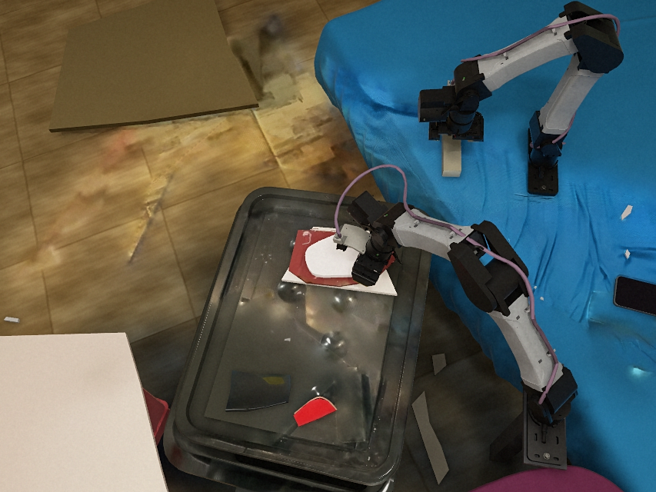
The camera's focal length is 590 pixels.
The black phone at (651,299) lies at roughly 1.30m from the camera.
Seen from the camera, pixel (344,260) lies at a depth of 1.41m.
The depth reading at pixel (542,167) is 1.45m.
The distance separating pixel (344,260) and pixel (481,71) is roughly 0.52m.
